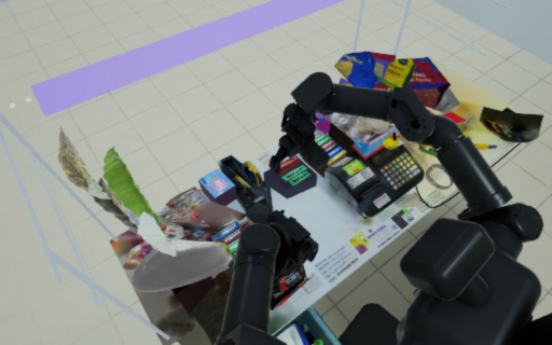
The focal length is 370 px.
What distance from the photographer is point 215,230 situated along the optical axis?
1.12m

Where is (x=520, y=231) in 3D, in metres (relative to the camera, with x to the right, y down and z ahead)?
(0.514, 0.124, 0.772)

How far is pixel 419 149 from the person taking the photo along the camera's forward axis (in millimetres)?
1361

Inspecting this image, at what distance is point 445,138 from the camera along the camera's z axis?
2.820 feet

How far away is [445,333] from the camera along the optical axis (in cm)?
65.9

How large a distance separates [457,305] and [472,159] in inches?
13.12

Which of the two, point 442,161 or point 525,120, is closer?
point 442,161

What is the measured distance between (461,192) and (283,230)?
0.46 m

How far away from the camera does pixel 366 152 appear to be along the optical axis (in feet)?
3.81

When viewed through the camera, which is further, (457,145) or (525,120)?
(525,120)

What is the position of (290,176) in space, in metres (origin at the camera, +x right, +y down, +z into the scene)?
(0.048, 0.012, 1.210)

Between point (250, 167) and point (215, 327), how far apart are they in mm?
463

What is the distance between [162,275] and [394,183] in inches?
29.39

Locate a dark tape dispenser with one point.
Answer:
(246, 177)

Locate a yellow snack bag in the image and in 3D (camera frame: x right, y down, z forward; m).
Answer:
(396, 68), at (0.347, -0.301, 1.059)

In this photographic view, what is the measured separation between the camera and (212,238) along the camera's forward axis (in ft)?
3.15

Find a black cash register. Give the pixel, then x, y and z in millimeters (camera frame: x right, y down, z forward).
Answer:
(350,181), at (236, 29, 1153)

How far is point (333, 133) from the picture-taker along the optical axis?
128.4 centimetres

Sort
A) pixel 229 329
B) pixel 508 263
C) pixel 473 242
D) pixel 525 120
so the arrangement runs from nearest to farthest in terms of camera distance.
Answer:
pixel 229 329 < pixel 473 242 < pixel 508 263 < pixel 525 120

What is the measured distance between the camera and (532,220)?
790 mm
